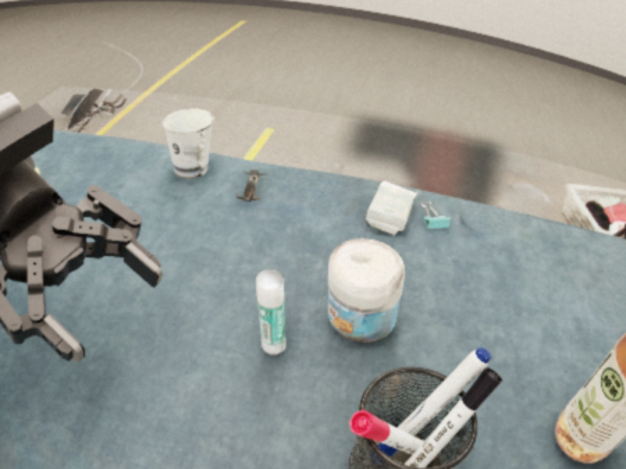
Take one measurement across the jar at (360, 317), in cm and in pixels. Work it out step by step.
True span: about 7.0 cm
Edge pixels: (328, 313), (394, 323)
Span in the image = sqrt((394 - 328)^2 + (323 - 313)^2) = 67 px
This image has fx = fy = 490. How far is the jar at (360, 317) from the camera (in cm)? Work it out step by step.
Depth = focal length * true span / span in the image = 490 * 7.0 / 67 = 51.2 cm
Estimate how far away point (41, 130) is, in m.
0.297
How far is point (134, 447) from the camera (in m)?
0.385
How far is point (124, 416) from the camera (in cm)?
40.3
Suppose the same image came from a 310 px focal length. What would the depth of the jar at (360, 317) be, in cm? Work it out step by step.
Depth = focal length * true span / span in the image = 310 * 7.0 / 67 = 32.4 cm
